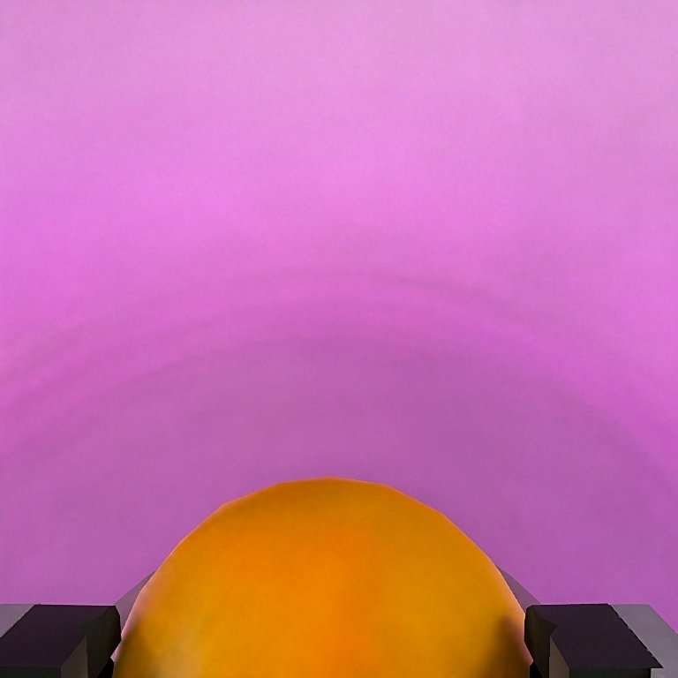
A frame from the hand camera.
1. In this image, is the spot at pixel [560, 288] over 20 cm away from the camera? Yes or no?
no
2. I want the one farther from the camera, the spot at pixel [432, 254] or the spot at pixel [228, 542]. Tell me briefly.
It would be the spot at pixel [432, 254].
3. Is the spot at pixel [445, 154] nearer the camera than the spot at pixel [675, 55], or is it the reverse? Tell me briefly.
The spot at pixel [675, 55], by the look of it.
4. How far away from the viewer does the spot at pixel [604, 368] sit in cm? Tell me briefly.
15.3 cm or so.
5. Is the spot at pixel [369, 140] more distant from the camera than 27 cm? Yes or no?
no
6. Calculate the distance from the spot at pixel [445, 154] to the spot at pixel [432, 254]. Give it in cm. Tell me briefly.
Best guess: 2.8 cm.
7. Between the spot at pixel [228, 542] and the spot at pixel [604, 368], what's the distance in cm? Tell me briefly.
It comes to 10.5 cm.
